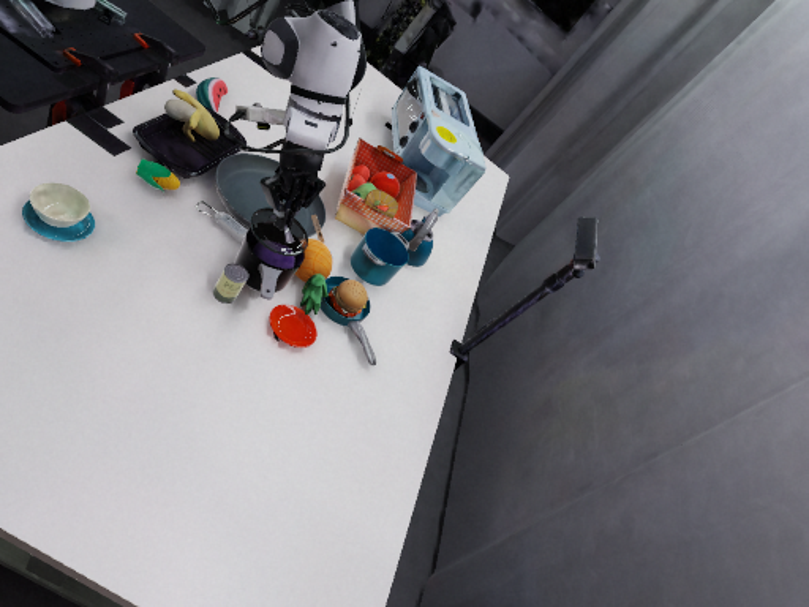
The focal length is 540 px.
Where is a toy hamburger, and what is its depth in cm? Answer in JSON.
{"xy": [351, 299], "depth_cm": 106.4}
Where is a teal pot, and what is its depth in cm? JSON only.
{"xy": [389, 247], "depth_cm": 126.9}
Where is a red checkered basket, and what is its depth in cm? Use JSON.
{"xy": [362, 214], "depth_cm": 126.9}
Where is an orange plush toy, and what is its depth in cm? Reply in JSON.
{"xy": [310, 269], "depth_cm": 105.3}
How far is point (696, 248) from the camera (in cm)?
151.3
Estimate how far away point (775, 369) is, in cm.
106.5
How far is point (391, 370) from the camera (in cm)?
109.3
